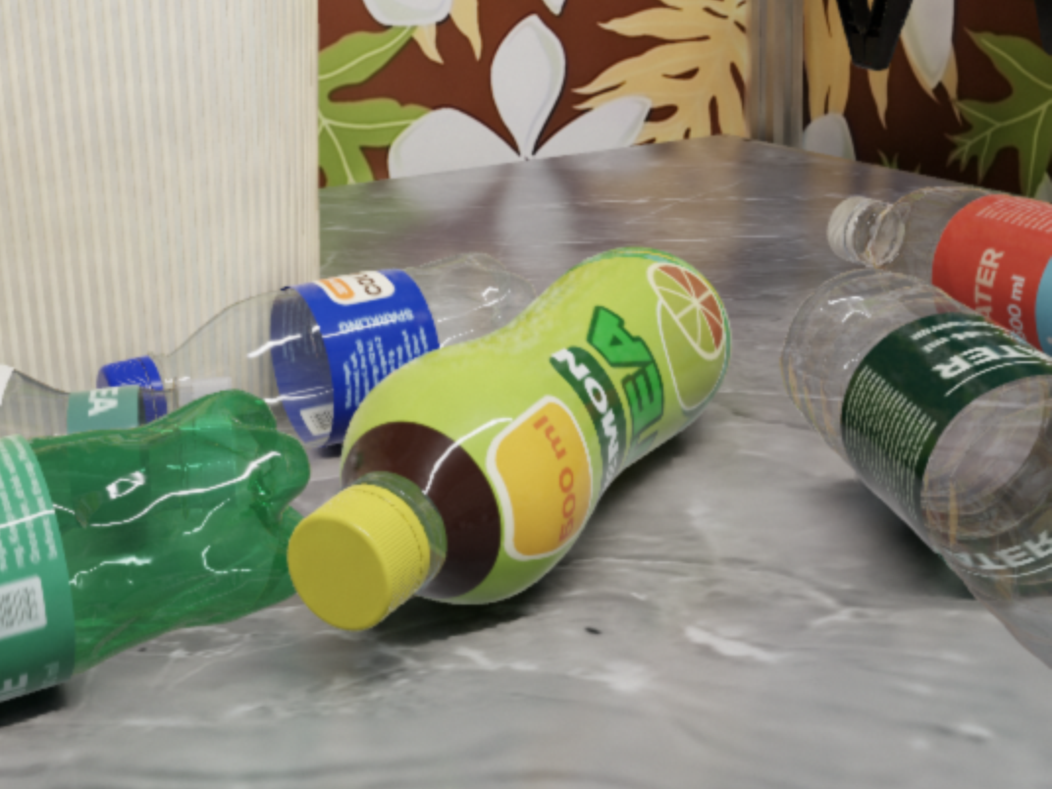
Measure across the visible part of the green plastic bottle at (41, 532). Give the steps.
Physical size ≈ 5.9 cm
Endpoints: (19, 434), (75, 675)
Size in the image = √((75 − 19)² + (675 − 434)²) = 247 px
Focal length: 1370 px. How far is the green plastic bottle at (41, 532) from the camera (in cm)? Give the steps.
Distance = focal length × physical size ÷ size in the image = 1370 × 5.9 ÷ 247 = 32.7 cm
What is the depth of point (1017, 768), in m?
0.29
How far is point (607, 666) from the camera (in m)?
0.34
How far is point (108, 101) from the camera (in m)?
0.46
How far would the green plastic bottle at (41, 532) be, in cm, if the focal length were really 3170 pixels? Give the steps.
Distance = focal length × physical size ÷ size in the image = 3170 × 5.9 ÷ 247 = 75.7 cm
